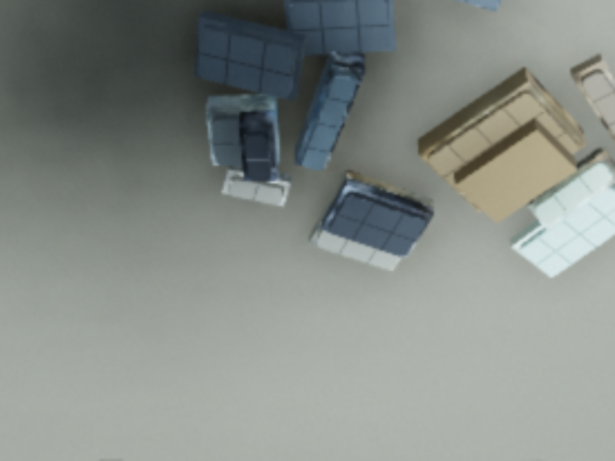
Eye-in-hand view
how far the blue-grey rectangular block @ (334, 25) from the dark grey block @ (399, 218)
Looks like 2.2 in.
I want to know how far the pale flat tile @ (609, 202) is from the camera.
Roughly 11.6 in from the viewpoint.
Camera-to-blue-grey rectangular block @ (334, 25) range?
Roughly 10.4 in from the viewpoint.
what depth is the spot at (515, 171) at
Looks like 11.0 in.
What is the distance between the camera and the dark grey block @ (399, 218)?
I'd estimate 11.7 in.
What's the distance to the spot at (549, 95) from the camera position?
It's roughly 11.0 in from the lens.
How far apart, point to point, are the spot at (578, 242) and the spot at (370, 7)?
Straight line: 3.4 in.
